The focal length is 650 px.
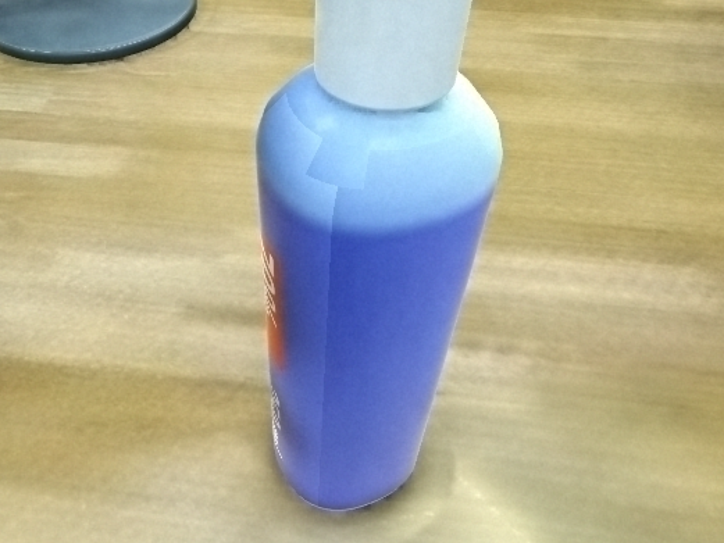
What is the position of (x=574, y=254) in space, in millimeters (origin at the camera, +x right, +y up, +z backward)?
(96, 6, -310)

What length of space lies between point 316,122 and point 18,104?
1.056ft

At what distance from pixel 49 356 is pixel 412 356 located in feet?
0.541

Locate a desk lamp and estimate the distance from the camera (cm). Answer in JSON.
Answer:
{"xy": [139, 13], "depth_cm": 44.0}

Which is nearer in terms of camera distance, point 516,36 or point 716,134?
point 716,134

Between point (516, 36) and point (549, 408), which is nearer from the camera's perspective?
point (549, 408)

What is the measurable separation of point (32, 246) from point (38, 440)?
107 mm

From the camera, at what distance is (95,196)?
31.7 centimetres

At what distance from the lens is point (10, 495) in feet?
0.668

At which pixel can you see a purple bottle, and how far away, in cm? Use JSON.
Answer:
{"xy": [359, 288], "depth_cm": 13.2}

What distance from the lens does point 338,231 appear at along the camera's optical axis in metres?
0.122

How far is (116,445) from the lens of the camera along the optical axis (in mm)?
221

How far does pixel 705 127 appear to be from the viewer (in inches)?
15.42

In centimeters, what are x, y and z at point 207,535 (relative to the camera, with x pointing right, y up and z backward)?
(-5.1, -8.7, -20.0)

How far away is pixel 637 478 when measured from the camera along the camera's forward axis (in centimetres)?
22.9

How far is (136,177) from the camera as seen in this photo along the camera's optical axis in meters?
0.330

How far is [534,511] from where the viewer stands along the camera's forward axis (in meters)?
0.217

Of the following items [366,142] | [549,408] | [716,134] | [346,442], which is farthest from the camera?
[716,134]

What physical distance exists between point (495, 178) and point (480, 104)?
14 mm
